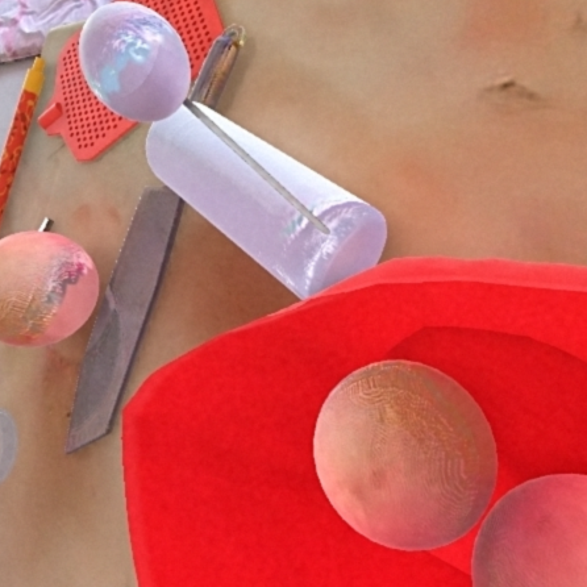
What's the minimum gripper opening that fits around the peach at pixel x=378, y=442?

roughly 61 millimeters

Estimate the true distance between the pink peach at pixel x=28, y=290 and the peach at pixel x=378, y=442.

roughly 213 millimeters

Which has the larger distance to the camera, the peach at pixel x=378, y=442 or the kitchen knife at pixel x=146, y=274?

the kitchen knife

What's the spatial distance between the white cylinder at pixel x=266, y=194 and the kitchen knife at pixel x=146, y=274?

roughly 123 millimeters

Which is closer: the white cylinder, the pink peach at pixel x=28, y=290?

the white cylinder

